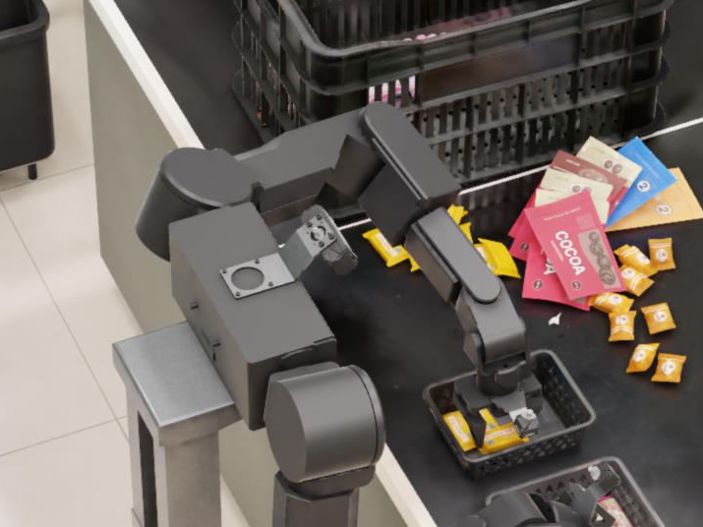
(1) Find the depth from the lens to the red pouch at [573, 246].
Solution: 4.5 m
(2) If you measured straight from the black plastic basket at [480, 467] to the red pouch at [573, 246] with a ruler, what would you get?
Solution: 0.4 m
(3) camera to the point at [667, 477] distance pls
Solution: 4.2 m
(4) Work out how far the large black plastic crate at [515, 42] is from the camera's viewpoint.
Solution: 4.5 m
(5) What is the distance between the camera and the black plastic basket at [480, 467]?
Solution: 4.2 m
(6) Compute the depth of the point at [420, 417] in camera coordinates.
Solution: 4.3 m
